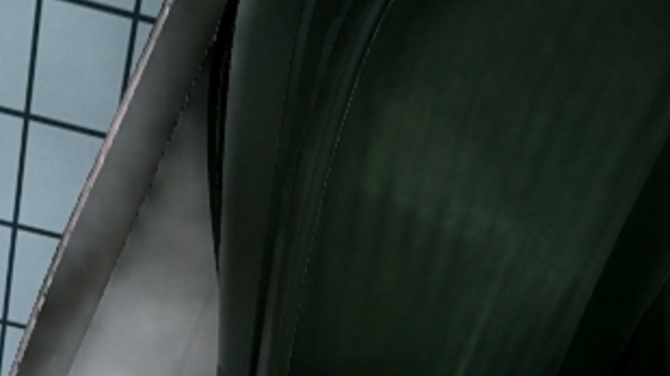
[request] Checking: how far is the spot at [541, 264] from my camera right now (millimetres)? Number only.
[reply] 119
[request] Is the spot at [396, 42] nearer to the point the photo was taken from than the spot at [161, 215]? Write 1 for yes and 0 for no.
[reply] 1
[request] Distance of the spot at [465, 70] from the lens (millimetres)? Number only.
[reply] 84
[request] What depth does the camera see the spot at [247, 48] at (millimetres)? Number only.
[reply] 75
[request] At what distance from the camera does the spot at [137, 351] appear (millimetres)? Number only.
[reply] 206
